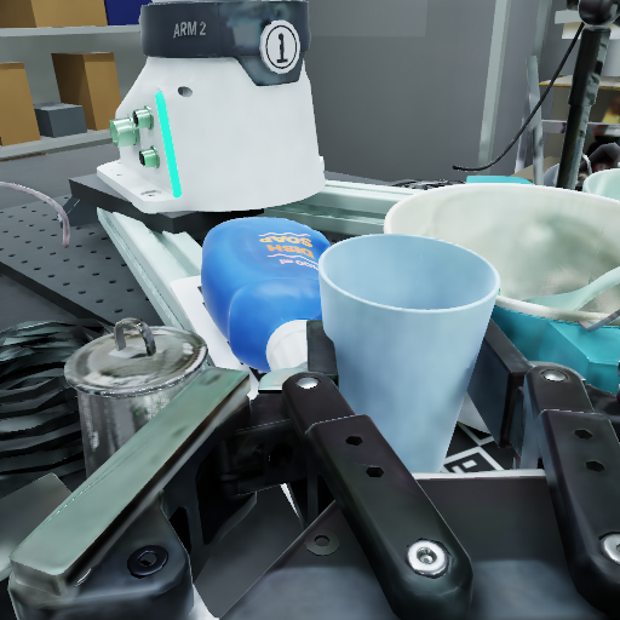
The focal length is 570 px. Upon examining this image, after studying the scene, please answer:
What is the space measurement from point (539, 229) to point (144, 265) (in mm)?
253

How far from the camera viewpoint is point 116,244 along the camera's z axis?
50.0cm

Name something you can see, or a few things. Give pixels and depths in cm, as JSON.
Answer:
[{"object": "blue bottle", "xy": [269, 253], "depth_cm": 25.4}, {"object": "lidded cylindrical container", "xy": [153, 355], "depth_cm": 22.7}]

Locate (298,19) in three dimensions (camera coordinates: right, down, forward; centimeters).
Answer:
(-0.8, -20.7, 40.7)

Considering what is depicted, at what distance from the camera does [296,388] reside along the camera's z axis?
0.124 meters

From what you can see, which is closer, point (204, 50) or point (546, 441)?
point (546, 441)

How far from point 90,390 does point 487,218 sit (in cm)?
19.5

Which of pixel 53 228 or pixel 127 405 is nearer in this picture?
pixel 127 405

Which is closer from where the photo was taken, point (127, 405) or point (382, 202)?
point (127, 405)

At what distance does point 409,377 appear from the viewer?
0.144m

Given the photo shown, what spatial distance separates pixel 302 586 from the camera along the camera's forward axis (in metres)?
0.078

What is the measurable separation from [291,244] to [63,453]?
146mm

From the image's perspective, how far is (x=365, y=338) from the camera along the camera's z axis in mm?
142

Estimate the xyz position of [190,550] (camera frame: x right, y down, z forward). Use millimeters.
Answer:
(-22, 45, 106)

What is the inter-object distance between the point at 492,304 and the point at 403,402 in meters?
0.034

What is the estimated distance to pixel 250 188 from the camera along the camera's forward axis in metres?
0.424

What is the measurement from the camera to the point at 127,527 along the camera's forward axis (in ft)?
0.280

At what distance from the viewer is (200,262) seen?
0.369m
